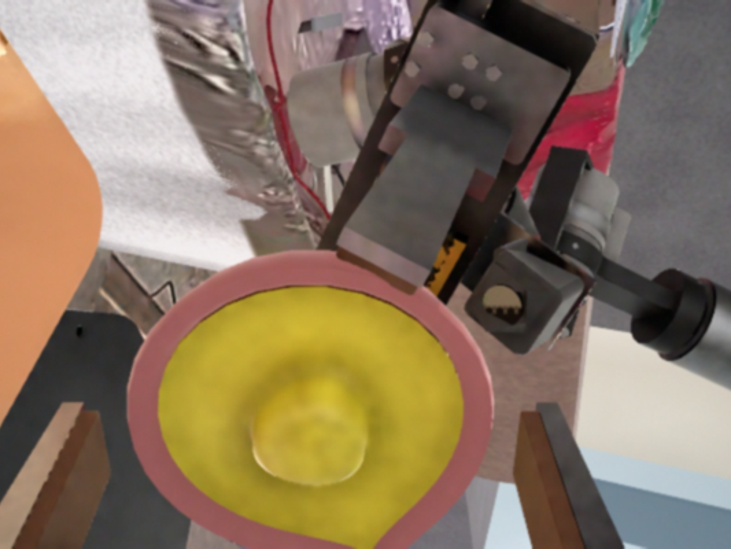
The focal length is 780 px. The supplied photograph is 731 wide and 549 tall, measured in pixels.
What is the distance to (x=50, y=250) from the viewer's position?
0.398 m

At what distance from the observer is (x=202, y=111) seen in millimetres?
587

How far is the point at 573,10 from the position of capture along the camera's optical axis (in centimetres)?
21.9

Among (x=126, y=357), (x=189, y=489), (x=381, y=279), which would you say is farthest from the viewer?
(x=126, y=357)

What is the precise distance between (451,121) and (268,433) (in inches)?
3.43

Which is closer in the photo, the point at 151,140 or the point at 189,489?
the point at 189,489

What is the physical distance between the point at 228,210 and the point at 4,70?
38.1cm

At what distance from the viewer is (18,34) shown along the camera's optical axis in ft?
1.968

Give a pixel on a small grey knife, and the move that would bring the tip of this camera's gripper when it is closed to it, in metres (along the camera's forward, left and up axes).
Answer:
(310, 26), offset (0.626, 0.044, 0.274)

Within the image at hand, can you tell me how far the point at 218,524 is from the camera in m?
0.159

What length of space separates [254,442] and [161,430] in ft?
0.069

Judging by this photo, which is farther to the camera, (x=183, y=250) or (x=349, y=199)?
(x=183, y=250)

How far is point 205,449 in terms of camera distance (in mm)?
153

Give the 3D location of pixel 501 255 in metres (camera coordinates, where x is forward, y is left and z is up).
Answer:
(0.218, -0.038, 0.005)

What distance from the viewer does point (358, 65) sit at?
41.5 centimetres

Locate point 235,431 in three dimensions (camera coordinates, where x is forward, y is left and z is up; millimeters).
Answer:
(151, 25, -31)

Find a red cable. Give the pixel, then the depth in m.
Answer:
(277,77), 0.673 m

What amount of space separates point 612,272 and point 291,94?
0.390 m

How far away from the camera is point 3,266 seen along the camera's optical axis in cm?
39.2
